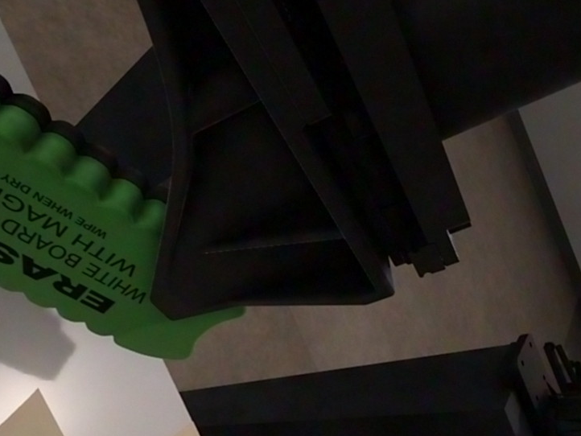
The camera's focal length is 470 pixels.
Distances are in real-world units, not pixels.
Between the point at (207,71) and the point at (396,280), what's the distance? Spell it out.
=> one hundred seventy-eight centimetres
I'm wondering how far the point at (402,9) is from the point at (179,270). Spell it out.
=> nine centimetres
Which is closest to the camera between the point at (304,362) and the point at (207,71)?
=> the point at (207,71)
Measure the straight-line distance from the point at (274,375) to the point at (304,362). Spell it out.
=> twelve centimetres
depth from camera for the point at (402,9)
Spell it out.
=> eight centimetres
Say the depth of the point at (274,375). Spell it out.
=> one hundred twenty-four centimetres
